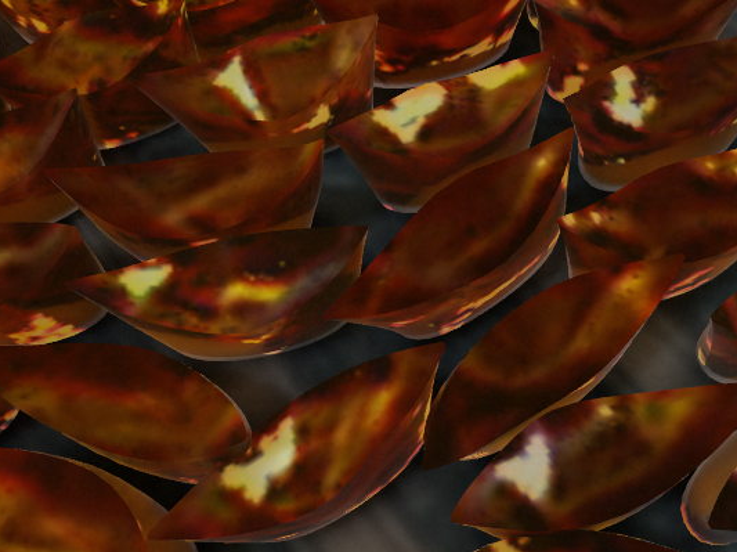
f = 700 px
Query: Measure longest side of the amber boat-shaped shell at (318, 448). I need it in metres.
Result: It's 0.053 m long.
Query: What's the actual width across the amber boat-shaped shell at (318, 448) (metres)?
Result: About 0.026 m across.
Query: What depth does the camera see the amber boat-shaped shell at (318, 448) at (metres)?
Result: Looks like 0.135 m.
